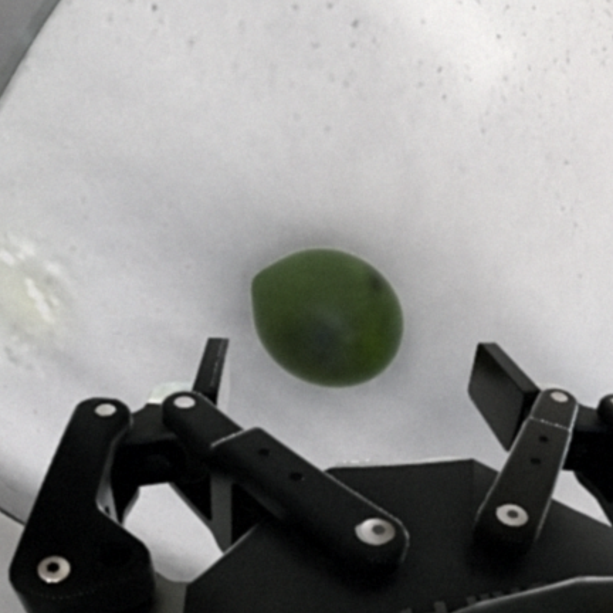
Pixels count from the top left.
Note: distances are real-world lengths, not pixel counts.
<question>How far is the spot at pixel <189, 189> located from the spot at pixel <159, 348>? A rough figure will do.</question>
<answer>9 cm</answer>
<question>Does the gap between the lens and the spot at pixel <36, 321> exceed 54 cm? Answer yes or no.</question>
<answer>No</answer>
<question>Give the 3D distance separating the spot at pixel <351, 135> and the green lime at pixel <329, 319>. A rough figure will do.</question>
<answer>8 cm</answer>
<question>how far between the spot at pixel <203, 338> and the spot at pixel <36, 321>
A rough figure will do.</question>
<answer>9 cm</answer>
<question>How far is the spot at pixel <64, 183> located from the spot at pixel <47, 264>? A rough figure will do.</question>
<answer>4 cm</answer>
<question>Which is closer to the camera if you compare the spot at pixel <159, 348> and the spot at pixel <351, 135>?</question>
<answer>The spot at pixel <351, 135></answer>
